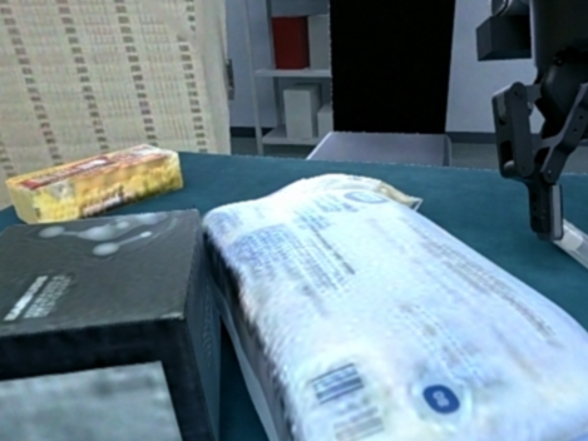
Q1. Please tell me the depth of point (557, 363) as seen from the camera.
A1. 13.6 centimetres.

Q2. How far is the yellow snack box at pixel (141, 173) beyond the black box at pixel (73, 362) as seen from the camera?
A2. 33.0 centimetres.

Q3. Identify whichever of point (164, 228) and point (220, 189) lies farther from the camera.
A3. Point (220, 189).

Q4. Nearer to camera: point (533, 373), or the black rectangular panel at pixel (411, 50)?
A4. Point (533, 373).

Q5. Say the depth of point (95, 50).
A5. 69.5 centimetres.

